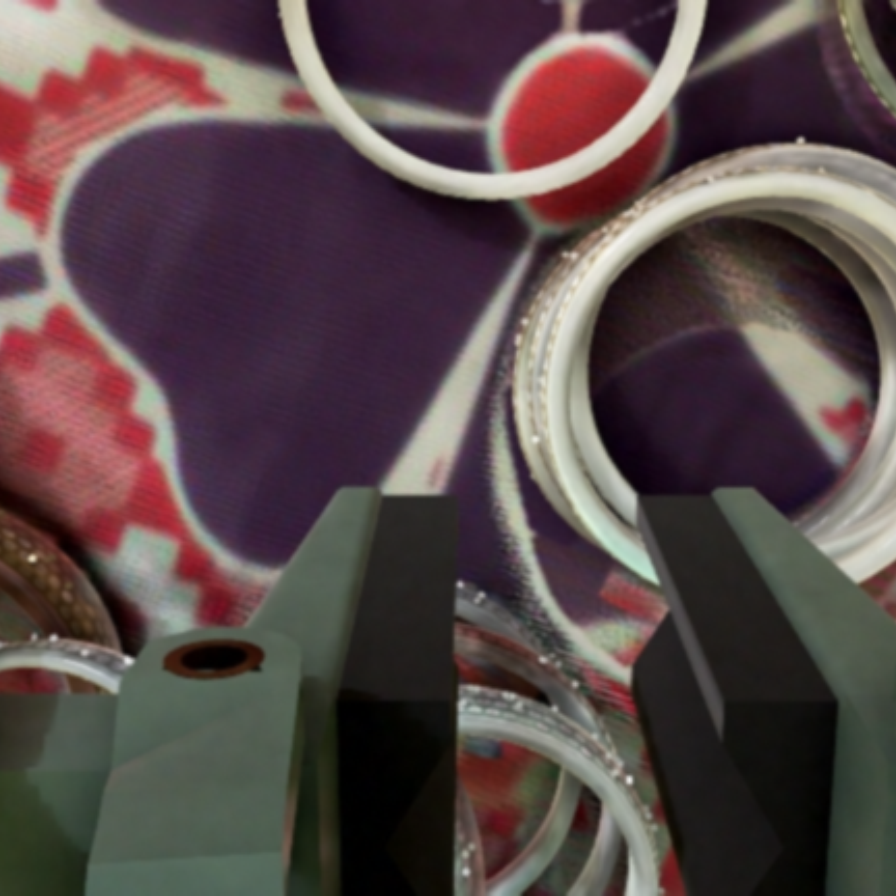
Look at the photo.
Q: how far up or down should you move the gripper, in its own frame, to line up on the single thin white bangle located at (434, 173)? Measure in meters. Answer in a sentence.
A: In the tool frame, the vertical correction needed to align with the single thin white bangle located at (434, 173) is 0.038 m up.
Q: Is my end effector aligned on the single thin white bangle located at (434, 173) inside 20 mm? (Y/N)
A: N.
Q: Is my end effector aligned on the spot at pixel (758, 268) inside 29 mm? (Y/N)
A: N.
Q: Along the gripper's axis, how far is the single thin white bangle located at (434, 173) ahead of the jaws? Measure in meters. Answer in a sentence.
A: Only counting the approach direction, the single thin white bangle located at (434, 173) is forward of the fingertip plane by 0.084 m.
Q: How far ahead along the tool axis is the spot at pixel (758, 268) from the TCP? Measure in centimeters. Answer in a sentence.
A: The approach depth from the fingertips to the spot at pixel (758, 268) is about 9.2 cm.
